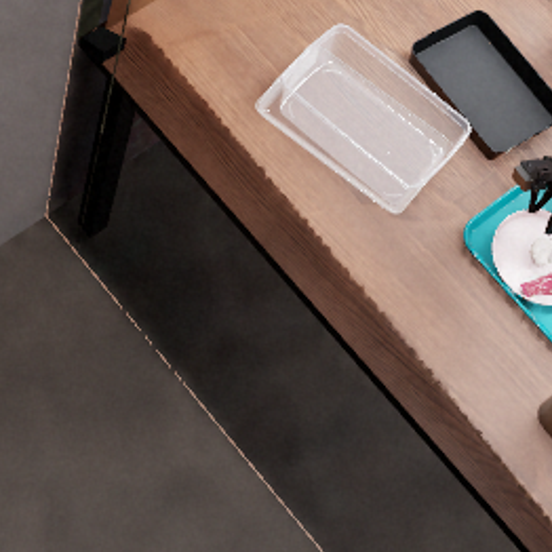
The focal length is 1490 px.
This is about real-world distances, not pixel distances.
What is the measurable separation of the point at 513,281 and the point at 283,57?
58.4 cm

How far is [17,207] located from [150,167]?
398 mm

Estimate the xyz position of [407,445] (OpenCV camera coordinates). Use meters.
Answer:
(0.283, 0.366, 3.331)

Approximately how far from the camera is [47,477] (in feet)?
10.274

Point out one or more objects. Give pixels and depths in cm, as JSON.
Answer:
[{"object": "pale pink plate", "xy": [508, 234], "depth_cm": 270.8}, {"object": "black bin", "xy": [491, 68], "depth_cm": 285.6}, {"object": "clear plastic bin", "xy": [388, 129], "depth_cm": 274.8}]

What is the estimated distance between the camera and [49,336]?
3.256 m

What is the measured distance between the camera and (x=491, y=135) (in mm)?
2793

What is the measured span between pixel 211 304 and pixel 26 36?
0.994 metres

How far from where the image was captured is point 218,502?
10.463 ft

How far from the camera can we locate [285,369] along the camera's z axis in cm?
334.1

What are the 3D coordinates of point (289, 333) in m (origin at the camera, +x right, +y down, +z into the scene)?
(0.029, 0.129, 3.378)

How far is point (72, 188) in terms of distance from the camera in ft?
10.979

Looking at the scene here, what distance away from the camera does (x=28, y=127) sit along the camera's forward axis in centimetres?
287.9

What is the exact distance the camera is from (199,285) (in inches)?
133.03
